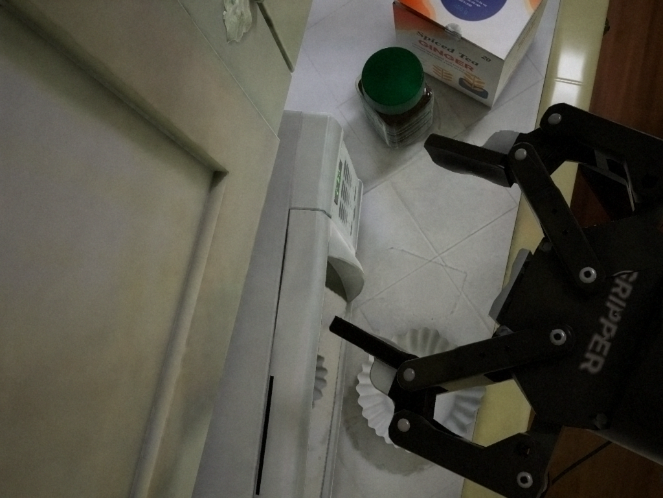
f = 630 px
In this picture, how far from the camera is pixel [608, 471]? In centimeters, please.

150.4 cm

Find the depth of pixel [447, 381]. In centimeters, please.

23.9 cm

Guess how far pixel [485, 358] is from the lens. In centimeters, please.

23.1 cm

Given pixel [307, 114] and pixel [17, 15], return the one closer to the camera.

pixel [17, 15]

